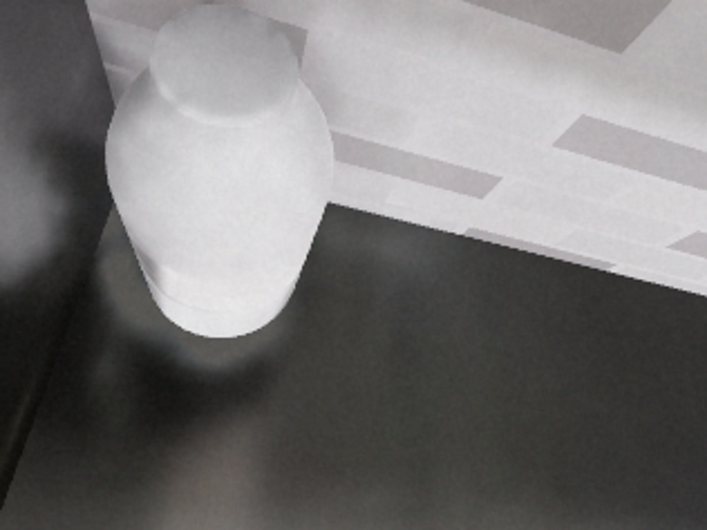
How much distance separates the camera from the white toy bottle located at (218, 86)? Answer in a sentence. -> The camera is 70 mm from the white toy bottle located at (218, 86).
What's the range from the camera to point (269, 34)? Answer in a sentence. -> I'd estimate 73 mm.
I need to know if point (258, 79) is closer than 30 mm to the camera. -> Nope
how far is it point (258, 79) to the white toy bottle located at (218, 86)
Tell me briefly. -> approx 4 mm
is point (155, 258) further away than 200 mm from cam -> Nope
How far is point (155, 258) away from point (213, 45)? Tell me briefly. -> 37 mm
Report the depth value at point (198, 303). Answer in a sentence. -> The depth is 113 mm.
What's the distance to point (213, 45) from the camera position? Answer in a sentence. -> It's roughly 71 mm from the lens.
